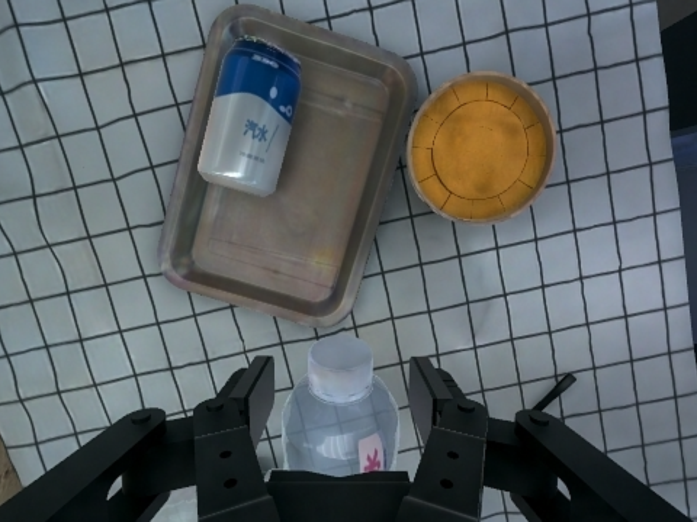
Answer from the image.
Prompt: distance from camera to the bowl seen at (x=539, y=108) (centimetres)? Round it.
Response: 28 cm

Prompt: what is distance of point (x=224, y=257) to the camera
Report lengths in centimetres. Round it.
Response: 34 cm

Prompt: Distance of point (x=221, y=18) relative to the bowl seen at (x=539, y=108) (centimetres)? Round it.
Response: 27 cm

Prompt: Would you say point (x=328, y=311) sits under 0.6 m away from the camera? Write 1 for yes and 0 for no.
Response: 1

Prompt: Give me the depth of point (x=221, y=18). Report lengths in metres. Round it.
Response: 0.30 m

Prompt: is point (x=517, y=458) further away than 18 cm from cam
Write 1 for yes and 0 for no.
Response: 0

